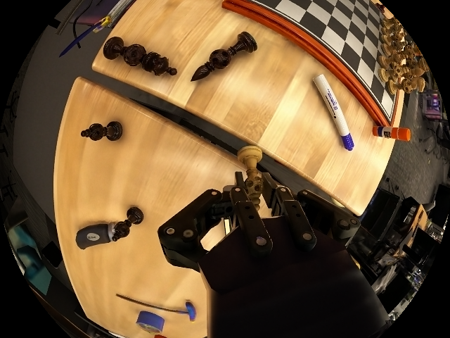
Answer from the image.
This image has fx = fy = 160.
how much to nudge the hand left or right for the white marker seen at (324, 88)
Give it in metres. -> 0.107 m to the right
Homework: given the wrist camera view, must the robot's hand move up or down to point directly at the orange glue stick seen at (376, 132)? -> Up
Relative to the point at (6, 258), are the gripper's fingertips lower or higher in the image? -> Higher
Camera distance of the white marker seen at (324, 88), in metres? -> About 0.164 m
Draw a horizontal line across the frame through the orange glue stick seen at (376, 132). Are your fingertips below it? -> Yes
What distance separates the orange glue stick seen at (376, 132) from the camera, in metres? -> About 0.184 m
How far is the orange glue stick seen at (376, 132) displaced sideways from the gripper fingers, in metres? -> 0.245 m to the right
